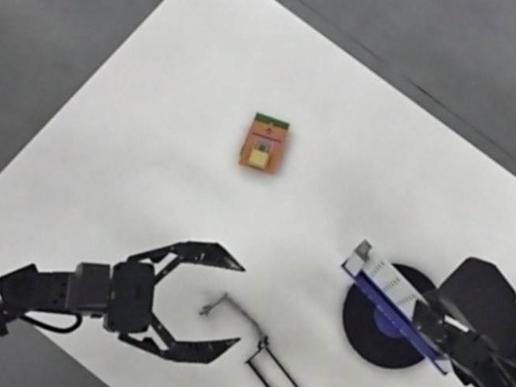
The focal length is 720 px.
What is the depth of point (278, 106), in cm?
110.6
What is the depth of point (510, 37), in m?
2.06
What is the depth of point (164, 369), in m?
1.00
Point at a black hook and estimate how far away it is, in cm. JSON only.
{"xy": [276, 361], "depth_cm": 100.7}
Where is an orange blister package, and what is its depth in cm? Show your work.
Location: (264, 155)
Endpoints: (255, 169), (270, 125)
Span in pixels = sqrt((270 - 255)**2 + (169 - 125)**2) = 46 px
Real span ~ 7.2 cm
Distance = focal length * real span / span in pixels = 720 * 7.2 / 46 = 112.7 cm
